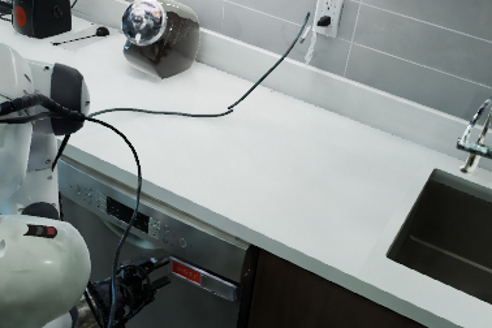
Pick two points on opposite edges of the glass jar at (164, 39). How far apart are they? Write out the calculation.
Actual span ~ 21.6 cm
Endpoints: (148, 73), (183, 4)
Span in the image = sqrt((183 - 148)**2 + (73 - 4)**2) = 77 px
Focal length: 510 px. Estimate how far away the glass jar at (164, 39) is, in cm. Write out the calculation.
Depth = focal length * actual span / span in the image = 510 * 21.6 / 77 = 143.1 cm
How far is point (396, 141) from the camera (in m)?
1.400
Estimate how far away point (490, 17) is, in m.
1.187
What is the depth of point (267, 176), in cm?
117.2
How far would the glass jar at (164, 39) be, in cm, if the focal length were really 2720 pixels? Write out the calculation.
Depth = focal length * actual span / span in the image = 2720 * 21.6 / 77 = 763.0 cm
